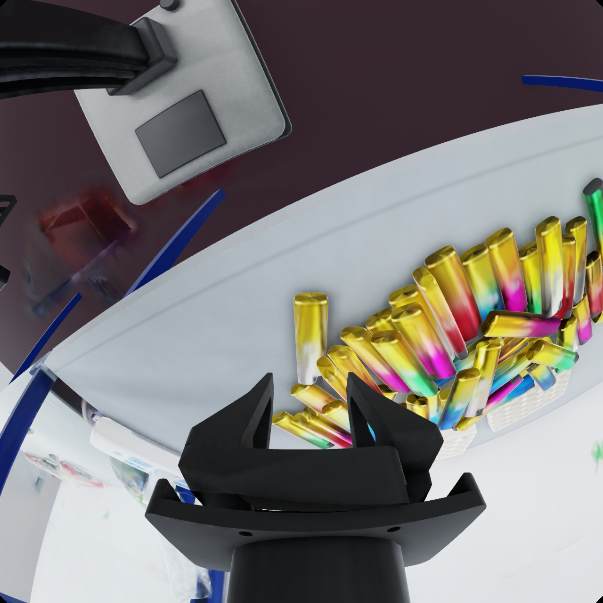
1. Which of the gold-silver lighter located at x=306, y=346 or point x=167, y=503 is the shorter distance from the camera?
Point x=167, y=503
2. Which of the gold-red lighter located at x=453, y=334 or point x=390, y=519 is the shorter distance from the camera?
Point x=390, y=519
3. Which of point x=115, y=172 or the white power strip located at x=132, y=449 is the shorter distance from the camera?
The white power strip located at x=132, y=449
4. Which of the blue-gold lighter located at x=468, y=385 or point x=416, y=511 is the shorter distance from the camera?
Point x=416, y=511
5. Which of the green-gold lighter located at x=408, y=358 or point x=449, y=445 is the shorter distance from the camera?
The green-gold lighter located at x=408, y=358
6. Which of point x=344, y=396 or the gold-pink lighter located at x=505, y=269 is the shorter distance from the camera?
The gold-pink lighter located at x=505, y=269
